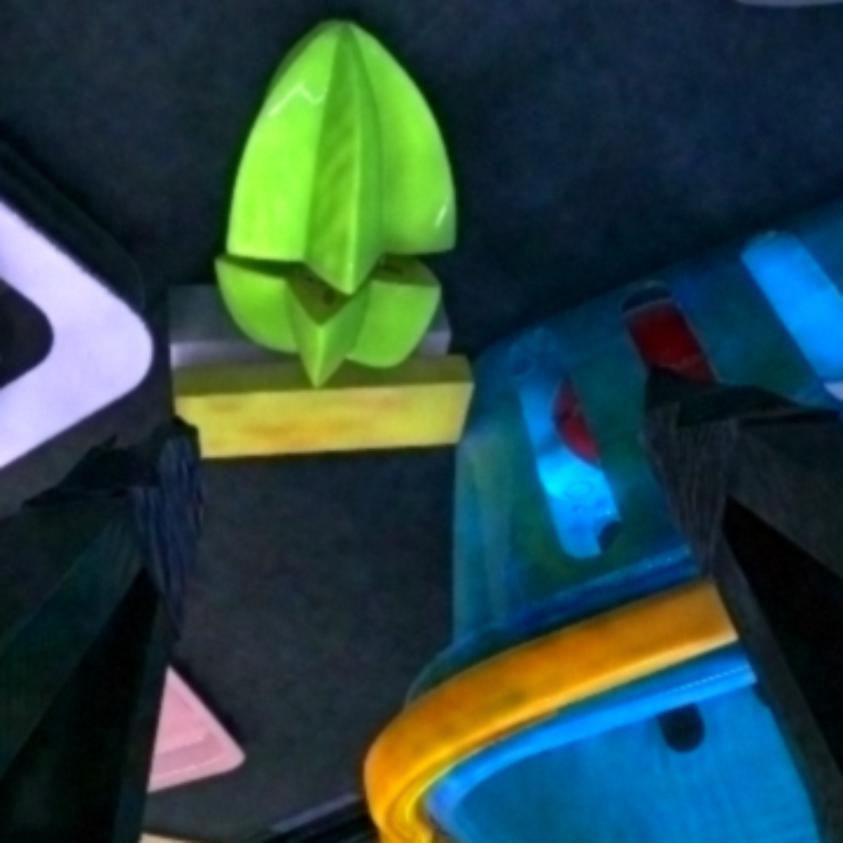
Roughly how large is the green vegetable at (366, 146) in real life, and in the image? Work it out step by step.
True size: about 4.4 cm
Edges: (322, 277), (395, 61)
Size in pixels = sqrt((395 - 322)^2 + (277 - 61)^2) = 228 px
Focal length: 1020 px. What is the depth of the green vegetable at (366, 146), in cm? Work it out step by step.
Distance from the camera = focal length * true size / size in pixels = 1020 * 4.4 / 228 = 19.7 cm
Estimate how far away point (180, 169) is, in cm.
23.5
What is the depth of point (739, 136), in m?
0.252
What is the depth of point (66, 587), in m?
0.096
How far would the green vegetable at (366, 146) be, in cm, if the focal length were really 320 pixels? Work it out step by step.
Distance from the camera = focal length * true size / size in pixels = 320 * 4.4 / 228 = 6.2 cm
